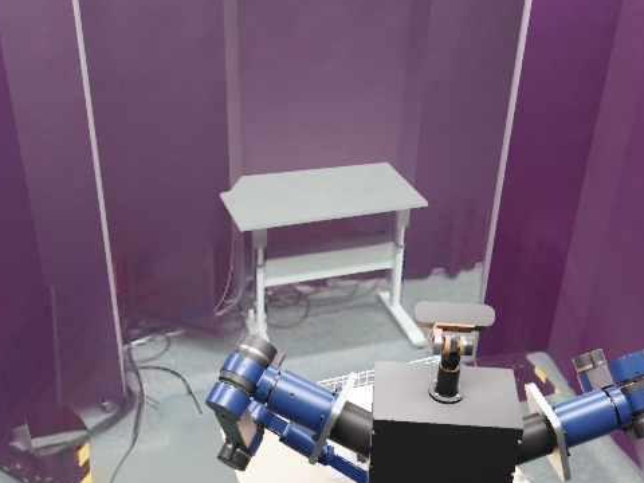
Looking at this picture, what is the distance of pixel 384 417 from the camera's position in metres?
1.568

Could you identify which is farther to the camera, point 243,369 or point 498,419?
point 243,369

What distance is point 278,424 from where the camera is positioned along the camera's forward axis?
1976 millimetres

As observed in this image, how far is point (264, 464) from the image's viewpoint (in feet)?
7.930

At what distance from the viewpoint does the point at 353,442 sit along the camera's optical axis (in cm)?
166.5

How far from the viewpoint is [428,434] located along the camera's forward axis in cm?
157.3

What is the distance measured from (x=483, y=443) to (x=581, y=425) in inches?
8.84

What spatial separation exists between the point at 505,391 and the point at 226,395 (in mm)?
563

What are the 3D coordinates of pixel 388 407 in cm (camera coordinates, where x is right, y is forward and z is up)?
(12.9, 159.5, -32.2)

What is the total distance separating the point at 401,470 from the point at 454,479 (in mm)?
107

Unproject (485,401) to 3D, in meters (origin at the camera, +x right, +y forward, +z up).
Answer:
(0.322, 1.614, -0.316)

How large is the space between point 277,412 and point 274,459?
0.796m

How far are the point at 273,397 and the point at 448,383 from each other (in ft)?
1.180

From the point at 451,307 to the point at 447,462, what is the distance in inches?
12.10

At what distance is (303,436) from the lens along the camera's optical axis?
1981 mm

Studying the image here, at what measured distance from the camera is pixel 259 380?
170.5cm

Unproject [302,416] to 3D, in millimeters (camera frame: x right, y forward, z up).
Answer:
(-40, 1677, -356)

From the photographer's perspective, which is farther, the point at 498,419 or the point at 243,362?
the point at 243,362

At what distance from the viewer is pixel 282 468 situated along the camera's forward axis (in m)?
2.404

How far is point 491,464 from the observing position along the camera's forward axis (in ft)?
5.255
